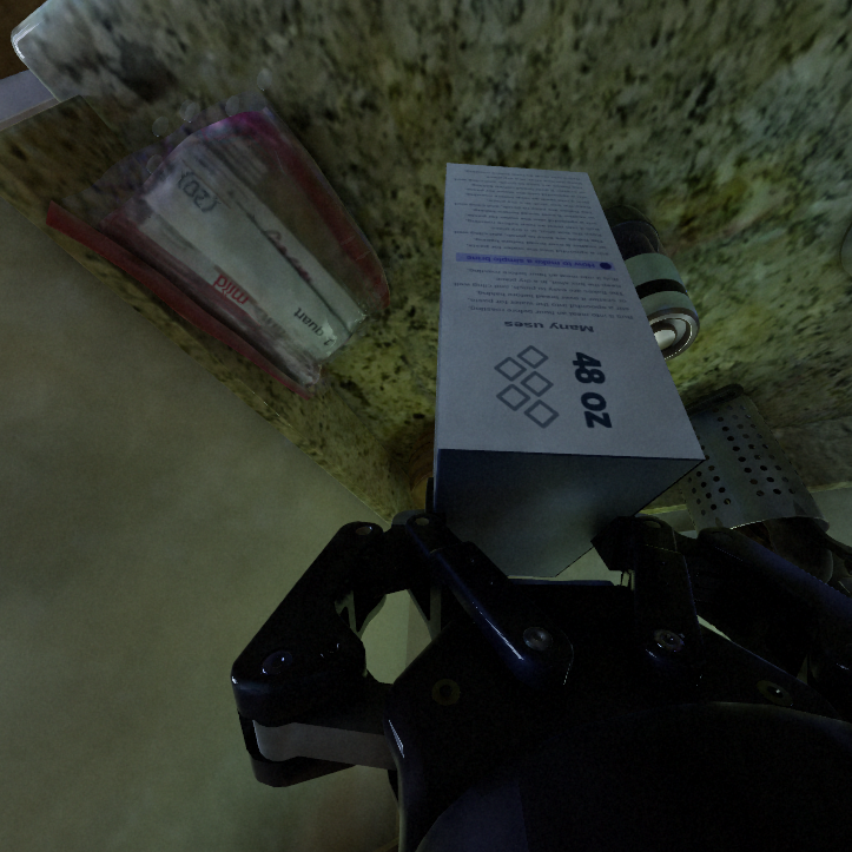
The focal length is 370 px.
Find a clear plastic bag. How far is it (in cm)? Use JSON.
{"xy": [255, 204], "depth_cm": 25.6}
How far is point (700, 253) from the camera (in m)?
0.34
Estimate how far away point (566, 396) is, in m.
0.11
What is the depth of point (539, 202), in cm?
16.6
